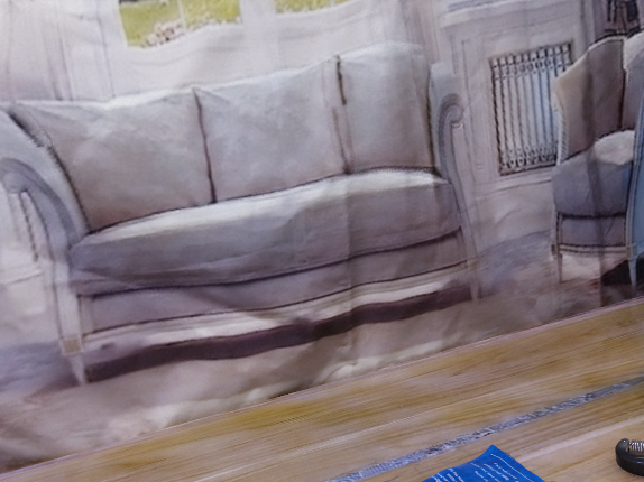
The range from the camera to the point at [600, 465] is 91.5 cm.
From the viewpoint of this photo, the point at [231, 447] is 107.2 cm away.
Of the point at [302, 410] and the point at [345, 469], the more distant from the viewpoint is the point at [302, 410].
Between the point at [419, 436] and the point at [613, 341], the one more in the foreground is the point at [419, 436].
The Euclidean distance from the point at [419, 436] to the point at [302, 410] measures 19.1 cm.
